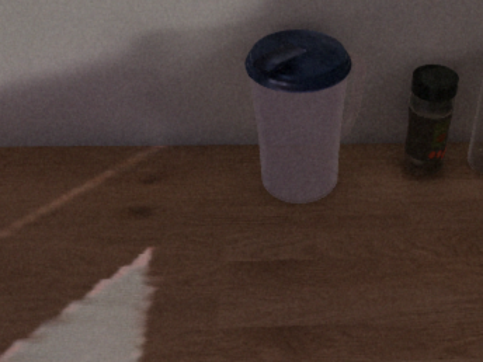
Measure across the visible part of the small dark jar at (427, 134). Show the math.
Actual size ~ 5.9 cm
Opposite edges: (407, 132), (447, 137)
Size in the image = sqrt((447 - 407)**2 + (137 - 132)**2) = 40 px
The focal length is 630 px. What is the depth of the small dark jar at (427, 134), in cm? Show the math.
Depth = focal length * actual size / size in the image = 630 * 5.9 / 40 = 92.9 cm
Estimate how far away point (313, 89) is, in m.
0.774
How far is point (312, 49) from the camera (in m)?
0.818
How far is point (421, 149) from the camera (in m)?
0.929
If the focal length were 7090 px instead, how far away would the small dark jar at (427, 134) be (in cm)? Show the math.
Depth = focal length * actual size / size in the image = 7090 * 5.9 / 40 = 1045.8 cm
